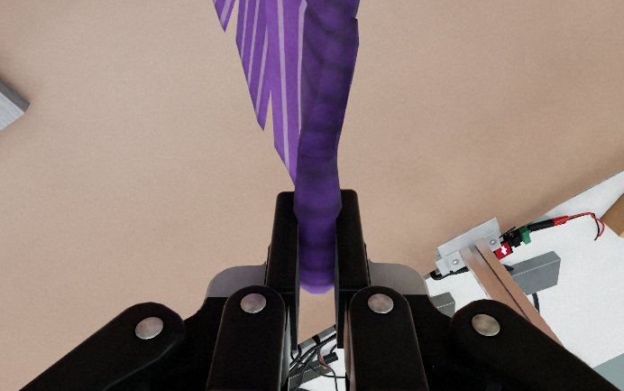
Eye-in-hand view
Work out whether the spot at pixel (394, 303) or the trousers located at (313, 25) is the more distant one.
Looks like the trousers located at (313, 25).

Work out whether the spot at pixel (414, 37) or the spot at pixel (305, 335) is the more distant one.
Looks like the spot at pixel (305, 335).

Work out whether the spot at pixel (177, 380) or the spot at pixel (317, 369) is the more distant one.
Looks like the spot at pixel (317, 369).

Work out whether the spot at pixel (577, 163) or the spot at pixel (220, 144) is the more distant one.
Looks like the spot at pixel (577, 163).

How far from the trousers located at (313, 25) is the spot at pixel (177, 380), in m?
Around 0.093 m.

